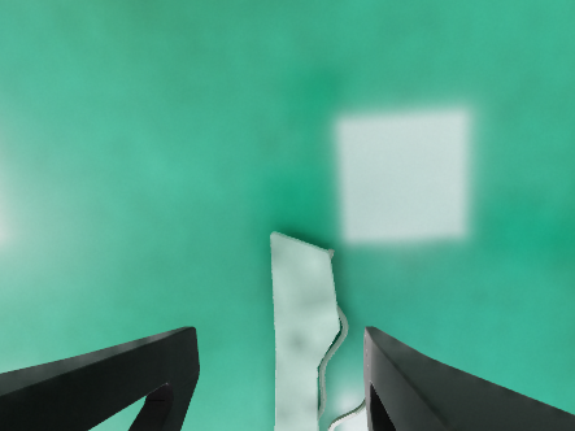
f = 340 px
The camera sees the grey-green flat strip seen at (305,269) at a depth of 13 cm.
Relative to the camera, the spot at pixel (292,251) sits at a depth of 13 cm.
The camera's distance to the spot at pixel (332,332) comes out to 14 cm.
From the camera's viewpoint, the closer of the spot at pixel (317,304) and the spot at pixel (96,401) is the spot at pixel (96,401).
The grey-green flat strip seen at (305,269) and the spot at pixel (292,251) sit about 1 cm from each other.
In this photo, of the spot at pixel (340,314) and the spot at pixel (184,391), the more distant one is the spot at pixel (340,314).
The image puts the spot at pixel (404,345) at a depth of 6 cm.
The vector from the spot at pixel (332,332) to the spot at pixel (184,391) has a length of 7 cm.
